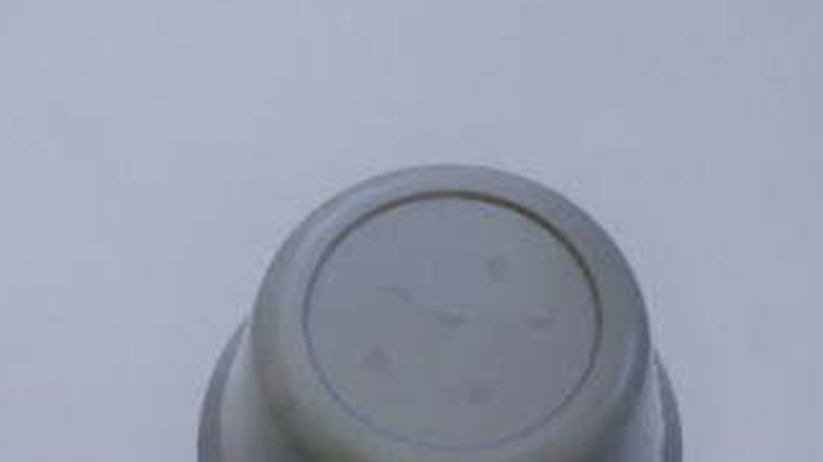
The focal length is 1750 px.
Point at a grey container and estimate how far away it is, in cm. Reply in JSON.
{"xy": [508, 409], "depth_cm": 12.0}
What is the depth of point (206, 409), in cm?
14.0
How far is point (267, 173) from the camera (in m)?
0.214
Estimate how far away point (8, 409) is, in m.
0.197
